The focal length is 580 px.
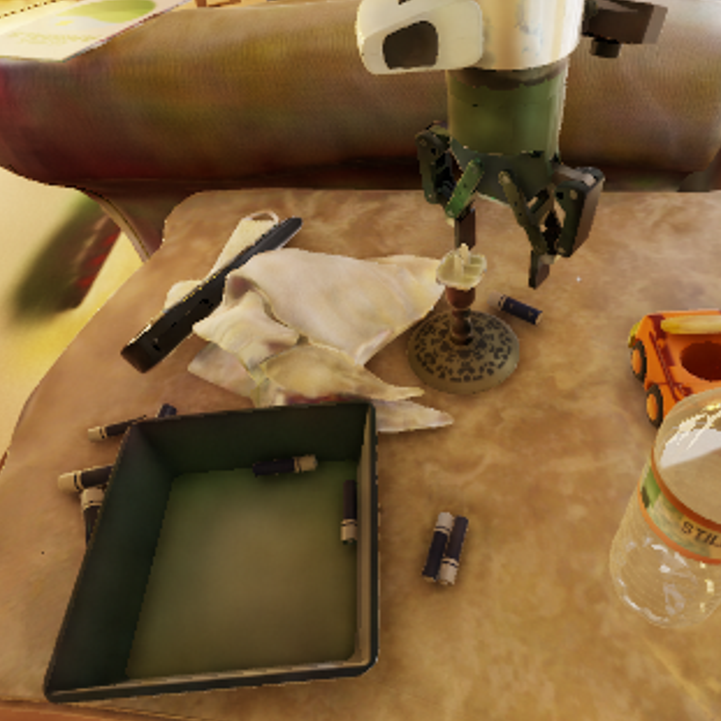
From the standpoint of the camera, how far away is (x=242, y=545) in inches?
15.70

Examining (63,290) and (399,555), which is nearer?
(399,555)

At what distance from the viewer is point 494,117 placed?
0.337 metres

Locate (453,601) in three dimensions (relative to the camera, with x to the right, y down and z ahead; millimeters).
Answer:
(59, 148, 354)

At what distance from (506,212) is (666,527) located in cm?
42.8

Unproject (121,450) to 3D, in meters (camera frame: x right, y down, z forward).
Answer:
(-0.156, 0.060, 0.410)

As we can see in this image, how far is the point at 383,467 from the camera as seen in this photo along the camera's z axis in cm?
42.5

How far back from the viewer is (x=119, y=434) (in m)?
0.480

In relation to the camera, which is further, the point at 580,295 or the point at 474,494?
the point at 580,295

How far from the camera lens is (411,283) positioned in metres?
0.525

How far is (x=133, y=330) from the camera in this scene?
56.6 centimetres

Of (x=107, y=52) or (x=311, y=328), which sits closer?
(x=311, y=328)

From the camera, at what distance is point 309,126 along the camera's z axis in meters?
0.667

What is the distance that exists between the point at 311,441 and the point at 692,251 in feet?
1.326

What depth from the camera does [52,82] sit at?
0.698 meters

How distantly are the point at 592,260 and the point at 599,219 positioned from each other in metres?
0.070

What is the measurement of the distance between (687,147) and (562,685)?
548mm
